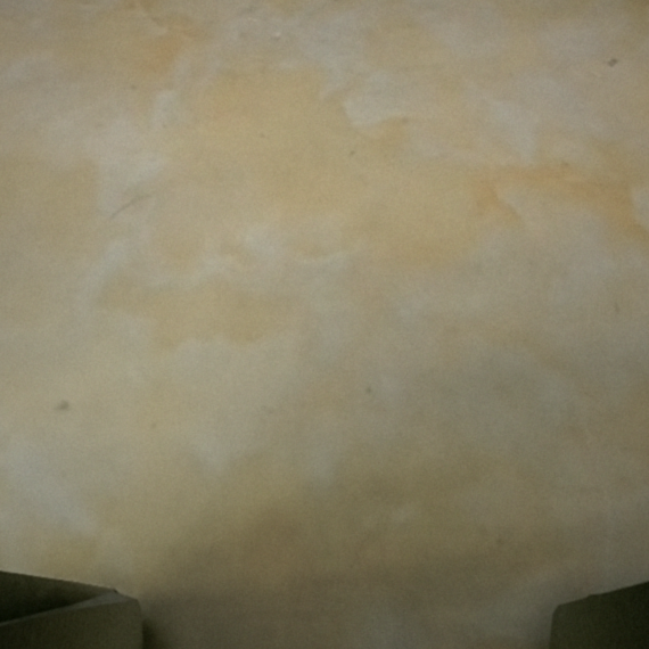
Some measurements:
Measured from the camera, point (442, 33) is 6.8 inches away.
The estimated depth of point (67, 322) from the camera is 5.0 inches.
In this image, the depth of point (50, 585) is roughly 2.8 inches.
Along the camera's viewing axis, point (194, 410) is 4.7 inches out.
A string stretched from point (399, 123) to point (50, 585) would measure 5.0 inches.
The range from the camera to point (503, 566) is 4.2 inches.
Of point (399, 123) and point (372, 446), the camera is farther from point (399, 123).
